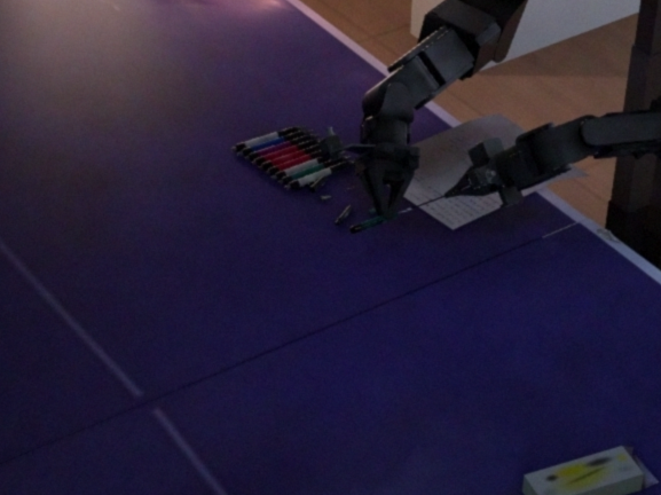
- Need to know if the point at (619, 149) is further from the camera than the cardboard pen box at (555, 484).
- yep
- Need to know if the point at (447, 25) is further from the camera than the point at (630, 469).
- yep
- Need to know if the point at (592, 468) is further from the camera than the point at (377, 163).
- nope
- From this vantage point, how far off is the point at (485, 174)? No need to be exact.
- around 2.4 metres
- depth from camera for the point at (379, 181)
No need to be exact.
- around 2.4 metres
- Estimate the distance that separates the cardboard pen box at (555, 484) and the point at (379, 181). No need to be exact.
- around 0.6 metres
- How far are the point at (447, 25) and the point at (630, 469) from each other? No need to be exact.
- around 0.8 metres
